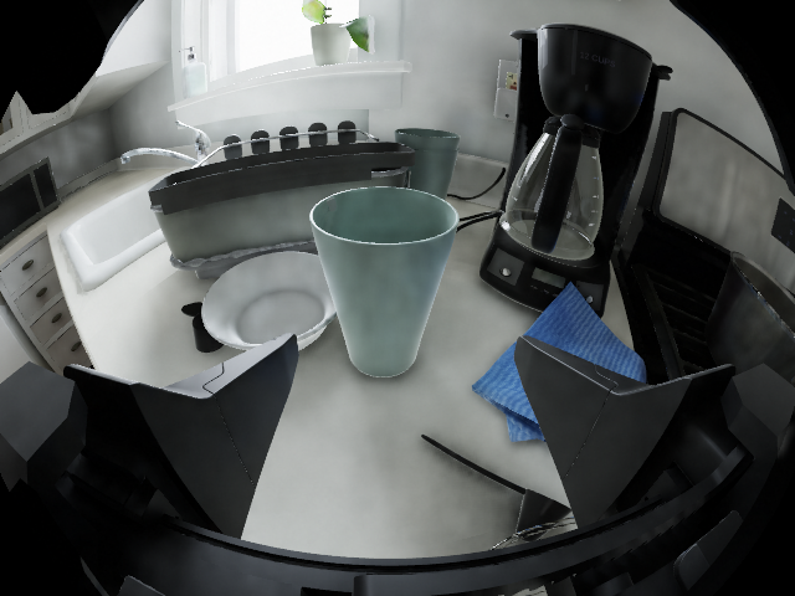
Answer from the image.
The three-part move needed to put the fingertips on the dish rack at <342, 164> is 0.054 metres left, 0.085 metres up and 0.207 metres forward.
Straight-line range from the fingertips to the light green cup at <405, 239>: 0.131 metres.
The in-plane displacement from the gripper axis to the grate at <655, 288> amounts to 0.347 metres right and 0.036 metres down.
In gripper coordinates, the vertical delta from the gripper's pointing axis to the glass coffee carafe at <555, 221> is 0.038 metres up.
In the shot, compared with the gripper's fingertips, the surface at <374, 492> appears lower.
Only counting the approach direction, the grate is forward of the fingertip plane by 0.179 metres.
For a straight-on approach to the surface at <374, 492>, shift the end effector 0.019 metres left and 0.113 metres down.
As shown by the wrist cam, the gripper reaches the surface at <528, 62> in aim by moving up.
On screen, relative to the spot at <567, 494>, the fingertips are higher.
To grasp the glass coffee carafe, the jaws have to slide right.
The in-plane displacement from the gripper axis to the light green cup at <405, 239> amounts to 0.005 metres right and 0.020 metres up.
